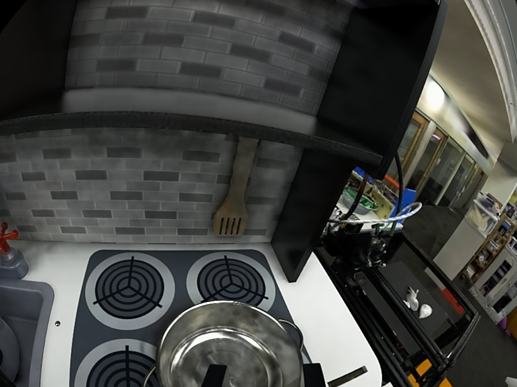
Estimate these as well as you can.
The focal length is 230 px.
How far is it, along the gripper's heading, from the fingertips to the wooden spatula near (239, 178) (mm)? Around 192 mm.
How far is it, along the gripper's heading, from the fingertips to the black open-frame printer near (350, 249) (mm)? Around 337 mm.
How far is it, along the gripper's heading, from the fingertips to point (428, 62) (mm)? Around 45 mm.
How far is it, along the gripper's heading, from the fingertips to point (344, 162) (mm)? Around 140 mm.
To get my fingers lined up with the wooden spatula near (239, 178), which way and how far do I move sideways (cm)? Left 3.5 cm.
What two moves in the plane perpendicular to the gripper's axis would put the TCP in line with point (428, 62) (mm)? Right 129 mm, up 194 mm.
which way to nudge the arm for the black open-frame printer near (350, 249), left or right Right.
